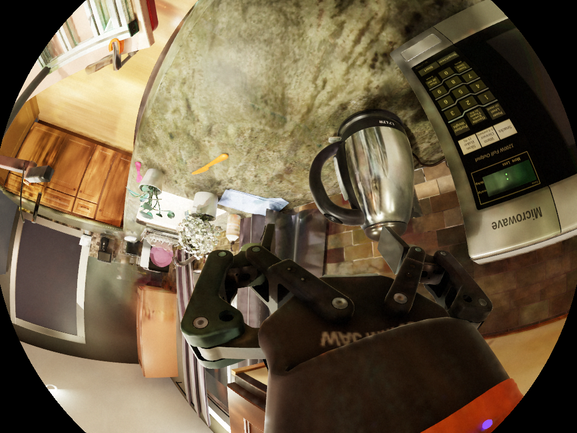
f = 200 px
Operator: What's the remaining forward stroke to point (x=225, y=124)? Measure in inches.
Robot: Estimated 11.3in.
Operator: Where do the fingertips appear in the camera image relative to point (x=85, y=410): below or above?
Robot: In the camera image, the fingertips are above point (x=85, y=410).
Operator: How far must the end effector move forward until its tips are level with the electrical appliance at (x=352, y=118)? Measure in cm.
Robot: Close to 25.6cm.
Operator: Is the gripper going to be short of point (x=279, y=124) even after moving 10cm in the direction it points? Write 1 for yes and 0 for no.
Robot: 1
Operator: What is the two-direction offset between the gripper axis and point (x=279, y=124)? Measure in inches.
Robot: It's 2.3in left and 4.2in up in the gripper's frame.
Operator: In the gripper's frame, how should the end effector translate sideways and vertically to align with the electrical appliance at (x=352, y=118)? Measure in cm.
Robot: It's 9.0cm right and 12.3cm up.
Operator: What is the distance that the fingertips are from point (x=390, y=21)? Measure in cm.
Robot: Roughly 30.5cm.
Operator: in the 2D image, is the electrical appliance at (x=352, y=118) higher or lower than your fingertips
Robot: The electrical appliance at (x=352, y=118) is higher in the 2D image.
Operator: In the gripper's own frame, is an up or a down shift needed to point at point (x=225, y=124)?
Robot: In the gripper's frame, the vertical direction toward point (x=225, y=124) is up.
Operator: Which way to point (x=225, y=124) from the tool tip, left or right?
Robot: Left!
